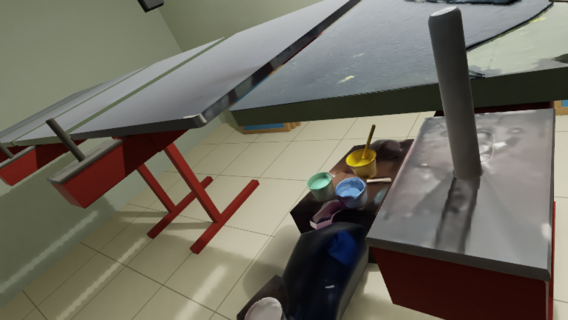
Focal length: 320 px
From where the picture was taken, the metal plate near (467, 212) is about 11.5 cm away.
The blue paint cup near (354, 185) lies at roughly 110.0 cm from the camera.
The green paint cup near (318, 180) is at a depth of 118.7 cm.
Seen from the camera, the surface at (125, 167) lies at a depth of 44.3 cm.
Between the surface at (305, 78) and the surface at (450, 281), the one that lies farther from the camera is the surface at (305, 78).
